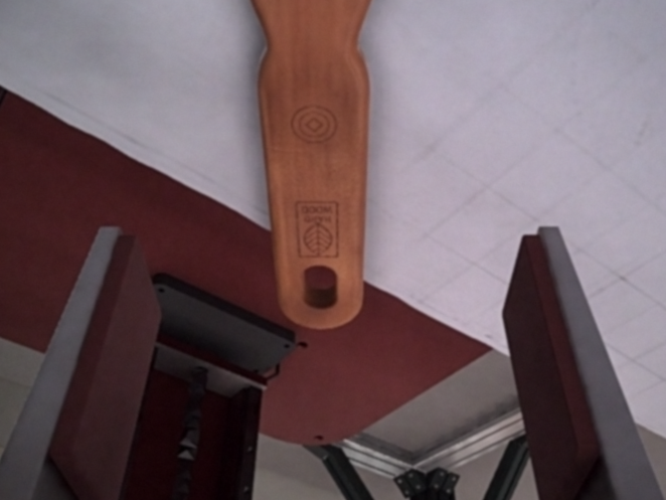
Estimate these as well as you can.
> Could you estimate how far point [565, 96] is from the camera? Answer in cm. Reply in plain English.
Approximately 15.7 centimeters.
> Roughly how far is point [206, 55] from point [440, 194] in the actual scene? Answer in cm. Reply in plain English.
I get 7.0 centimeters.
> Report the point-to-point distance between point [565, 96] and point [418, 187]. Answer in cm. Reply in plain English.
It's about 4.3 centimeters.
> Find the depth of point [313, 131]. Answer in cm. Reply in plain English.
That's 15.5 centimeters.
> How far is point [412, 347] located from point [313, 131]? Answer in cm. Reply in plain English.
Approximately 62.1 centimeters.
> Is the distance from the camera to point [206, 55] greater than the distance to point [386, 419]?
No.
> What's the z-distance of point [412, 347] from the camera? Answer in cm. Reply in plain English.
75.4 centimeters.
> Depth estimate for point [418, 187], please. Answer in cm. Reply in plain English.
I'd estimate 17.8 centimeters.
